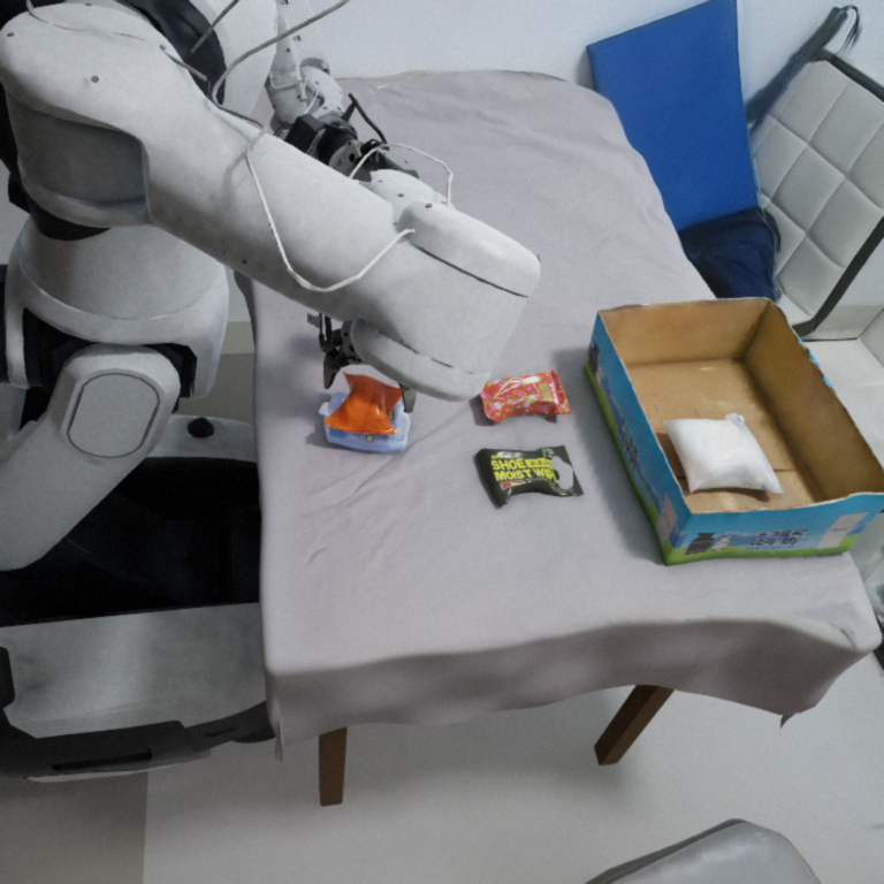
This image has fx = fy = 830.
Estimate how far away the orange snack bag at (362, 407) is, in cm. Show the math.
Physical size: about 7.2 cm
Edge pixels: (359, 432), (367, 375)
Size in pixels = sqrt((367 - 359)^2 + (432 - 375)^2) = 58 px
Depth = focal length * physical size / size in pixels = 830 * 7.2 / 58 = 103.0 cm
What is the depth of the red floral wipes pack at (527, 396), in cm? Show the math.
Physical size: about 11.3 cm
Edge pixels: (483, 404), (563, 390)
Size in pixels = sqrt((563 - 483)^2 + (404 - 390)^2) = 81 px
Depth = focal length * physical size / size in pixels = 830 * 11.3 / 81 = 115.8 cm
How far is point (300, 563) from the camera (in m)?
0.94
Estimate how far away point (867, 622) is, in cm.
99.5
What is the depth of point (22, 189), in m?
0.81
